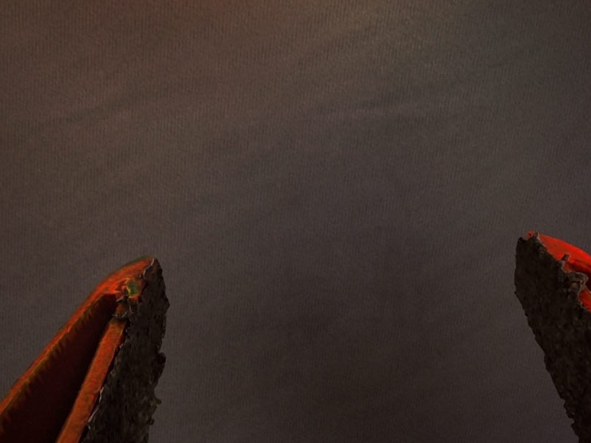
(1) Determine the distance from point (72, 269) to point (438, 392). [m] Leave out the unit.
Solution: 0.155
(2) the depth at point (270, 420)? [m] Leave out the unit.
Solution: 0.235
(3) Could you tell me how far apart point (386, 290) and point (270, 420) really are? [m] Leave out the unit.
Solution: 0.073
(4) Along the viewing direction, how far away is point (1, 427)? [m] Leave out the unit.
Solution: 0.064
